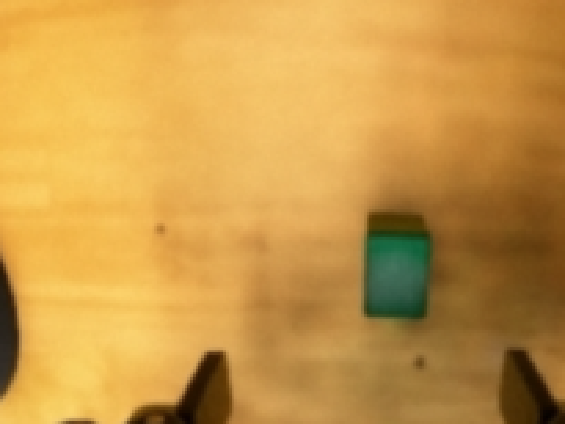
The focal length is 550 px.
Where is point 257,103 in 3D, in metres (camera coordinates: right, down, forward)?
(-0.012, -0.049, 0.244)

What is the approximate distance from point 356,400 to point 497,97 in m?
0.165

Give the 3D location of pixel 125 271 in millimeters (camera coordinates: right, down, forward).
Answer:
(-81, 29, 273)

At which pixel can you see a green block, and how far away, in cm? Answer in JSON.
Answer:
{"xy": [398, 290], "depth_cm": 21.1}

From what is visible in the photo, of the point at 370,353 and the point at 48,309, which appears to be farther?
the point at 48,309

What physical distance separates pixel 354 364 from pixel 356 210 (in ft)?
0.259

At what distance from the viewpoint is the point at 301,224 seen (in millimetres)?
253

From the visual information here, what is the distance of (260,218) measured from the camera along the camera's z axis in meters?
0.255

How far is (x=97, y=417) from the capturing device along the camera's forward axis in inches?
11.73

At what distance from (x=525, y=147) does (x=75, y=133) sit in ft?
0.701

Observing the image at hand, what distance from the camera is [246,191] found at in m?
0.254

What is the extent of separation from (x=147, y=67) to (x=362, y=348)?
17.1cm

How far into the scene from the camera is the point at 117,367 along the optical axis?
28.7 cm

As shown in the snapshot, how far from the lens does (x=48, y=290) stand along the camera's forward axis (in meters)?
0.284

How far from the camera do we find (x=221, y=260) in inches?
10.35

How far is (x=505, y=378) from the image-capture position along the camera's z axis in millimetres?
147
